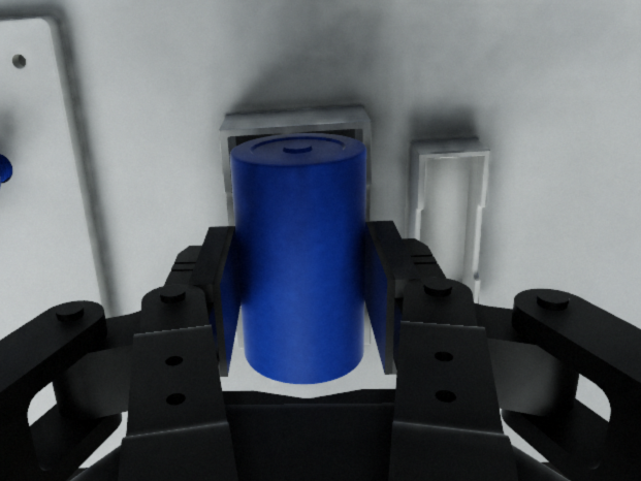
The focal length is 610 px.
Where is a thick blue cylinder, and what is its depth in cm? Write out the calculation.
Position in the image: (301, 298)
Endpoints: (298, 133), (298, 383)
Size in the image = 383 - 133 = 250 px
True size ~ 6.4 cm
Distance from the camera = focal length * true size / size in the image = 610 * 6.4 / 250 = 15.6 cm
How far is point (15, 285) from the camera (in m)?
0.190
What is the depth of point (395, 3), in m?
0.160
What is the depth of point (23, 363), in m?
0.097
